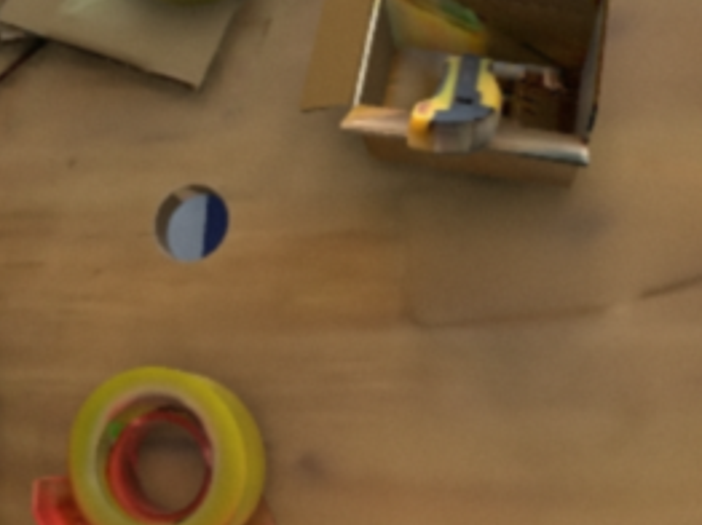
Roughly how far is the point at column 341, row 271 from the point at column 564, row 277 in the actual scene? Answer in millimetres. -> 137 mm
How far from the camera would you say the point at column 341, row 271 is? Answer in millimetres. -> 529 mm
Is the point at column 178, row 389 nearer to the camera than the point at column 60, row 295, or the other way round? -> the point at column 178, row 389
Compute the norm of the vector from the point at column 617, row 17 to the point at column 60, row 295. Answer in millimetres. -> 417 mm
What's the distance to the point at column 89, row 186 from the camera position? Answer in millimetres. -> 566 mm
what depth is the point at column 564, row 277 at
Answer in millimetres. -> 509 mm
